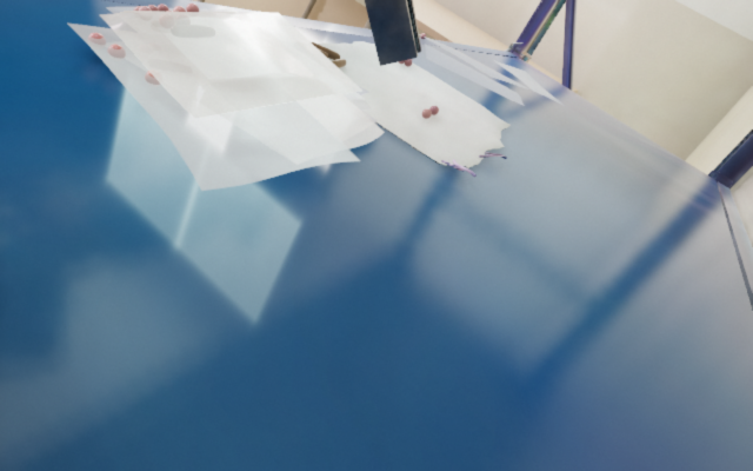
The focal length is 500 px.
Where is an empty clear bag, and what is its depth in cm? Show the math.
Position in the image: (438, 57)
Opposite edges: (426, 51), (521, 98)
Apparent size = √((521 - 426)² + (98 - 51)²) = 106 px
Actual size ≈ 11.1 cm
Distance from the camera = focal length · actual size / apparent size = 500 · 11.1 / 106 = 52.4 cm
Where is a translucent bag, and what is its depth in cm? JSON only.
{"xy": [250, 46], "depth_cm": 21.7}
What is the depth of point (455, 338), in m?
0.161
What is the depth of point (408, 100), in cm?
34.2
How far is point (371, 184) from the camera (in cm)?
22.1
